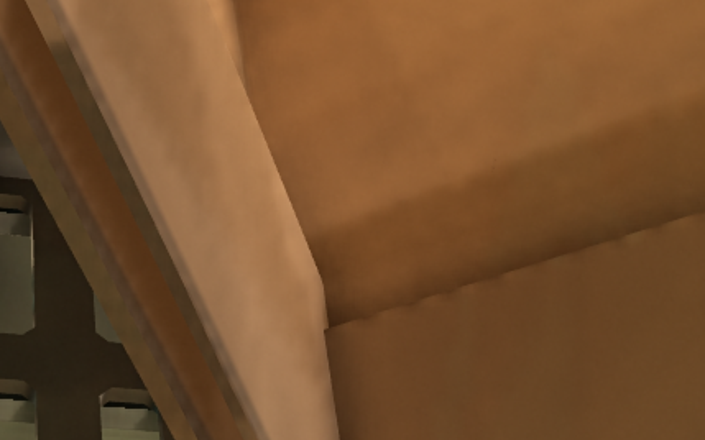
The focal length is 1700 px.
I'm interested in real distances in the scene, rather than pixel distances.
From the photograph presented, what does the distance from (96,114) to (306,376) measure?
0.06m

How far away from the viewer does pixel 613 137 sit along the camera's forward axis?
21.0 cm

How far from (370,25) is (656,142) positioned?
0.162 feet

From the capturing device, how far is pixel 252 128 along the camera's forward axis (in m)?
0.18

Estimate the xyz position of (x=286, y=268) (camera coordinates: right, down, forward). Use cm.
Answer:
(-0.7, 0.5, 17.9)

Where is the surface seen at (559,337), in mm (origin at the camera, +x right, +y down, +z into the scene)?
(22, 13, 185)

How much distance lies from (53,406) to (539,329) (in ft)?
0.27

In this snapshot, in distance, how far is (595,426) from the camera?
177mm

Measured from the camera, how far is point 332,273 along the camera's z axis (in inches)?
8.14

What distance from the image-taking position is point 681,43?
218 mm

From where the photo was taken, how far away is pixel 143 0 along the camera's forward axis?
5.56 inches

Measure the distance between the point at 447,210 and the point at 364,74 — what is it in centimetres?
3.1

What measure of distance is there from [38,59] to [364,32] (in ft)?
0.39

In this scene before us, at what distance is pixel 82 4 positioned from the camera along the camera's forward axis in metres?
0.12

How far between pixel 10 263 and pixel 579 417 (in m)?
0.18

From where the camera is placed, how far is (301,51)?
0.24m

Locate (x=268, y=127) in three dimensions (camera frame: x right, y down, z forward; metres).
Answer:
(-0.011, -0.013, 0.229)

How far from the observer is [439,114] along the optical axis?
8.72 inches
